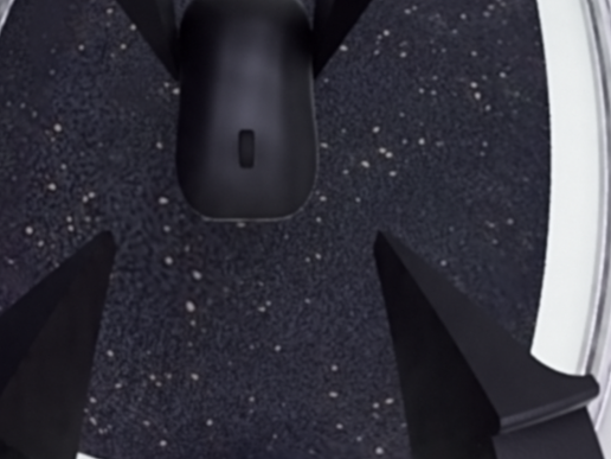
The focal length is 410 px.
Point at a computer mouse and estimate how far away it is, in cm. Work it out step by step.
Pixel: (270, 153)
Edges: (179, 103), (313, 103)
Span in pixels = 313 - 179 = 134 px
Physical span ≈ 5.9 cm
Depth = focal length · physical span / span in pixels = 410 · 5.9 / 134 = 18.1 cm
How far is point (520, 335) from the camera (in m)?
0.309
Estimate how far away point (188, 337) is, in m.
0.312
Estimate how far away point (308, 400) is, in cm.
30.3
